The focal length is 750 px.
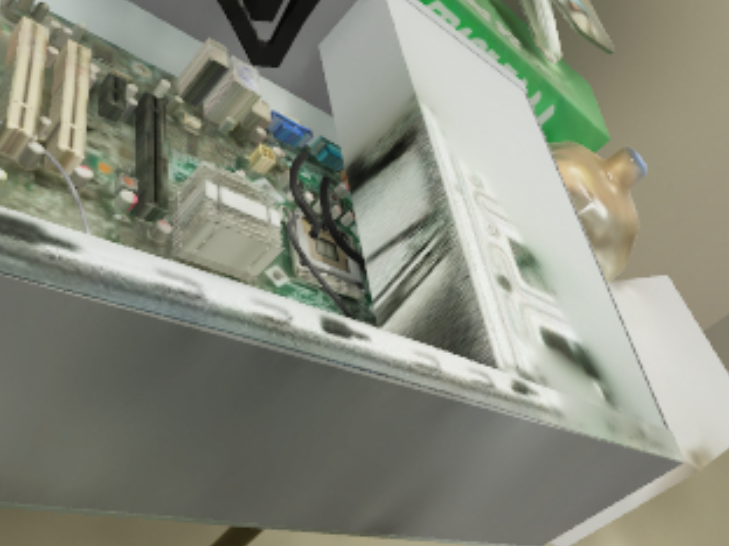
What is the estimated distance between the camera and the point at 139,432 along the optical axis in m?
0.276

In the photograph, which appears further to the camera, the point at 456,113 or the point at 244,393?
the point at 456,113

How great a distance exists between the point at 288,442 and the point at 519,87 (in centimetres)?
40.1

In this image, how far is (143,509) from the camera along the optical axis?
12.54 inches

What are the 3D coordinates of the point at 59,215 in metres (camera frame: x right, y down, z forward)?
(-0.131, -0.024, 0.390)

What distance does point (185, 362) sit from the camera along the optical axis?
0.819ft

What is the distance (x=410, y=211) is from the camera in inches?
16.64

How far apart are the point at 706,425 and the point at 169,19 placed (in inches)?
39.08

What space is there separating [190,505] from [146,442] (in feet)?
0.179

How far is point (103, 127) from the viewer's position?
1.464 ft

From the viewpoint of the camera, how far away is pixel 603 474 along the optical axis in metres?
0.381

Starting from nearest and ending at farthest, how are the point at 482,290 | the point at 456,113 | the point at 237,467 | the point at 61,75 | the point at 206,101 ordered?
the point at 237,467 → the point at 482,290 → the point at 61,75 → the point at 456,113 → the point at 206,101

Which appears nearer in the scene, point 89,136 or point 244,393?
point 244,393

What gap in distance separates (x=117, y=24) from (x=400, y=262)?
23.7cm

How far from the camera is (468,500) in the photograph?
372 millimetres

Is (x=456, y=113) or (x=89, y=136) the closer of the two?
(x=89, y=136)

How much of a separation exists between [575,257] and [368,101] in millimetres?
162

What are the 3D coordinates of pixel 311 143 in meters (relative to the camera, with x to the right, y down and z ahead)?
(-0.033, -0.092, 0.577)

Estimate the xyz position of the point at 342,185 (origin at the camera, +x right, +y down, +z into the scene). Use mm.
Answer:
(-11, -60, 547)

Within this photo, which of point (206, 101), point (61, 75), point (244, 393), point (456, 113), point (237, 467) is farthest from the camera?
point (206, 101)

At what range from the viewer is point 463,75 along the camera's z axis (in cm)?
53.0

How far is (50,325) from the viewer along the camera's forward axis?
0.228m

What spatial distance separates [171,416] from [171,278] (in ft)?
0.178
